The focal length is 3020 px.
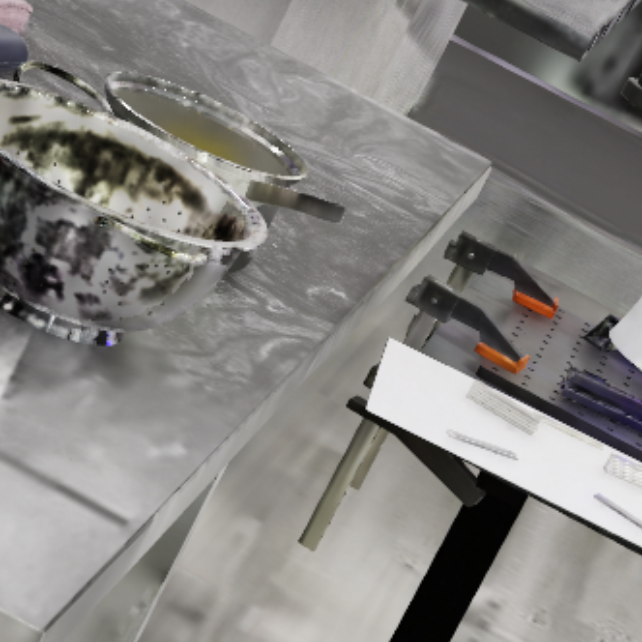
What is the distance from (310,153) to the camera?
289.7 cm

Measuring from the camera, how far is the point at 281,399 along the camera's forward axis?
89.07 inches

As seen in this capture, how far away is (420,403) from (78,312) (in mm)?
305

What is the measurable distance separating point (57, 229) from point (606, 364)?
694mm

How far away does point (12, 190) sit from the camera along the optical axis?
2.01 metres

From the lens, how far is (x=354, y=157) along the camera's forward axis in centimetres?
296.6

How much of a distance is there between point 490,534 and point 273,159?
0.36 m

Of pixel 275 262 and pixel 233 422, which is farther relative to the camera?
pixel 275 262

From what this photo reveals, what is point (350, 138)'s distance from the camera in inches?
119.47

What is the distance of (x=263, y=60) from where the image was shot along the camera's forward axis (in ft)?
10.42

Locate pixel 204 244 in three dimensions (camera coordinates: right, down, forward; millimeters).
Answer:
(-78, -51, 2022)

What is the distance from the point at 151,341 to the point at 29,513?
40.8cm

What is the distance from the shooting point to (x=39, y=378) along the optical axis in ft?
6.52

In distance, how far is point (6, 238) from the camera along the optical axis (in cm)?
202.4

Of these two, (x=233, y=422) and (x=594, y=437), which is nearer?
(x=233, y=422)

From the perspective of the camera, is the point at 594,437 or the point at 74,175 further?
the point at 594,437

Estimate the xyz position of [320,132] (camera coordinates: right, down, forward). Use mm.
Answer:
(-1, -187, 2996)
